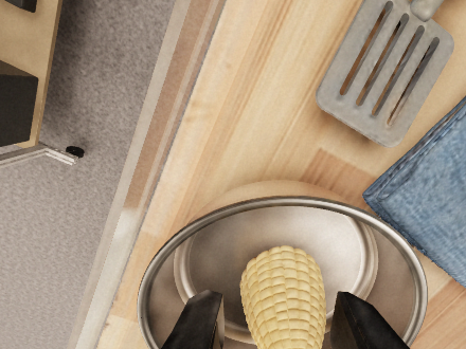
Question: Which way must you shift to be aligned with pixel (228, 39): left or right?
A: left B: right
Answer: A: left

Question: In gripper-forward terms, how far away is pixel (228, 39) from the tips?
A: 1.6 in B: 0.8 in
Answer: B: 0.8 in

